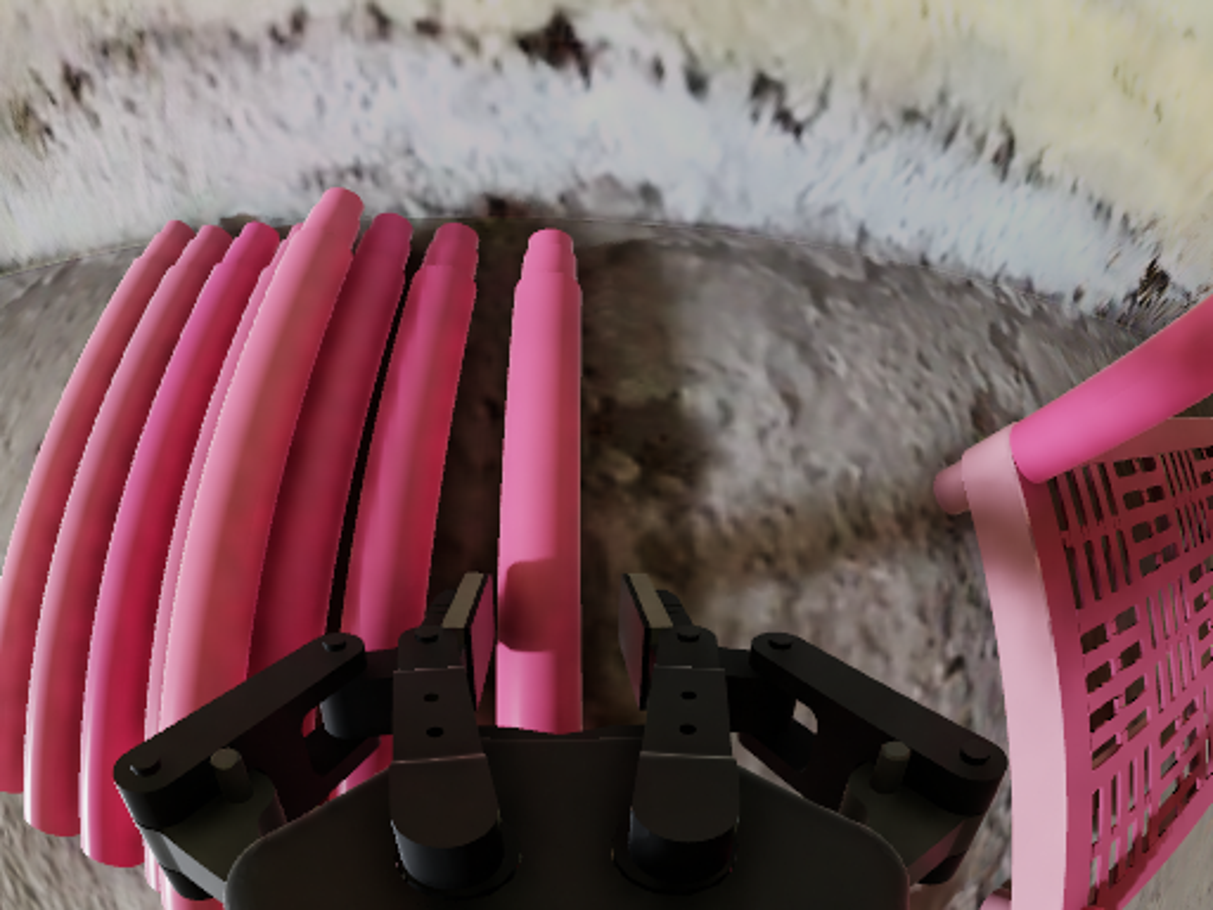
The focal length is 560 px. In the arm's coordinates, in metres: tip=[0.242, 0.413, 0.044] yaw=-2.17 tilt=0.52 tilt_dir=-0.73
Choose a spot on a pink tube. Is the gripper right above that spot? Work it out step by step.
Pink tube: at (531, 427)
Going straight down, the gripper lands at: (555, 615)
Gap right in the image: about -0.008 m
Gap up in the image: about 0.056 m
Image right, in the arm's axes = (cos(yaw), sin(yaw)) = (cos(-2.17), sin(-2.17)) = (-0.564, -0.826)
Image up, in the arm's axes = (-sin(yaw), cos(yaw)) = (0.826, -0.564)
Move = gap right * image right + gap up * image up = -0.008 * (-0.564, -0.826) + 0.056 * (0.826, -0.564) = (0.051, -0.025) m
Target = tip + move = (0.242, 0.413) + (0.051, -0.025) = (0.293, 0.388) m
Length of the move = sqrt(0.051^2 + (-0.025)^2) = 0.057 m
Lined up (within 0.02 m)? 0.057 >= 0.02, so no
